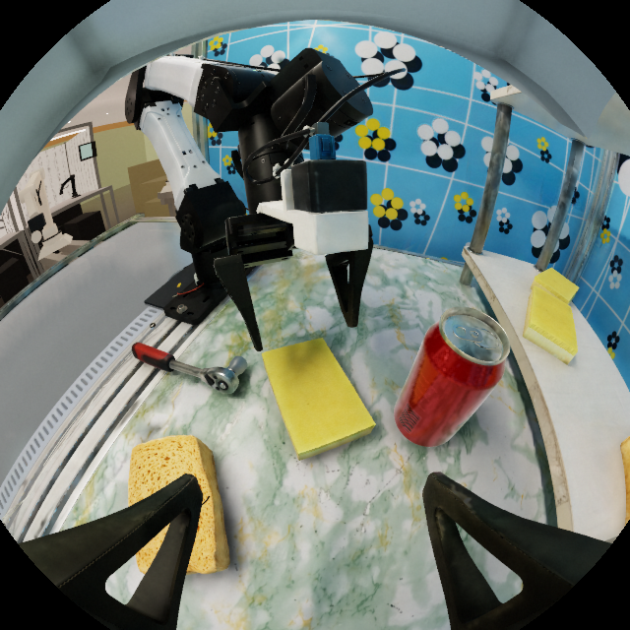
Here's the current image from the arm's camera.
### Quick one: depth of the red soda can at column 427, row 394 (centimetres)?
16.0 cm.

### I'm trying to figure out if the ratchet wrench at column 149, row 356 or the yellow cleaning sponge at column 550, row 332 is closer to the camera. Which?
The yellow cleaning sponge.

### Work out how far the spot at column 478, row 457 is from the camera's viewpoint. Answer in centimetres.
18.3 cm.

### is the spot at column 338, row 520 behind the spot at column 213, row 429 depth-wise
(Y/N)
N.

### how far apart the red soda can at column 427, row 394 and the yellow cleaning sponge at column 550, row 332
Answer in centimetres.
17.6 cm.

### From this vantage point, how far off is the spot at column 322, row 569 (centimetres)?
12.0 cm.

